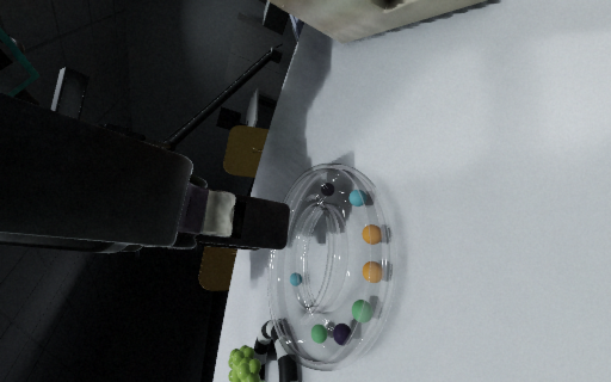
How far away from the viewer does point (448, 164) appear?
0.225 ft

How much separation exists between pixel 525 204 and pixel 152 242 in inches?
3.54

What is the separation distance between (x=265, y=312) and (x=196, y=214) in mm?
131

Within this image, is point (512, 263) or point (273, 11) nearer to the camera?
point (512, 263)

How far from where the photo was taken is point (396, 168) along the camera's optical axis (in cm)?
8.7

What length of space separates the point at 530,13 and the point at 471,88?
1.9 cm

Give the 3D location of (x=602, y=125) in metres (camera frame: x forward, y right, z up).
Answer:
(0.043, 0.056, 0.012)

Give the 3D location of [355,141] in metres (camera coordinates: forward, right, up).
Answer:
(0.116, 0.025, 0.025)

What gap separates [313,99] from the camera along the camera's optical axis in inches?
7.22

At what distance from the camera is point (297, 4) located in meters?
0.12

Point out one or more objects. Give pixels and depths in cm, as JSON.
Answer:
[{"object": "green ring", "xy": [251, 367], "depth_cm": 11.7}, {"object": "clear ring", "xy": [370, 285], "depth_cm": 6.5}]

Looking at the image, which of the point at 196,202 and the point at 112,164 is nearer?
the point at 112,164

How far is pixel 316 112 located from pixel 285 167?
0.196 feet

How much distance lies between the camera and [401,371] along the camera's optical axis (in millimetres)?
68

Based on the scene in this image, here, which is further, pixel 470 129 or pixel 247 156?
pixel 247 156

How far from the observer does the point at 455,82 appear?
2.85 inches

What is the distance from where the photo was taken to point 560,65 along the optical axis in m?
0.05

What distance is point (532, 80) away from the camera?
5.4cm
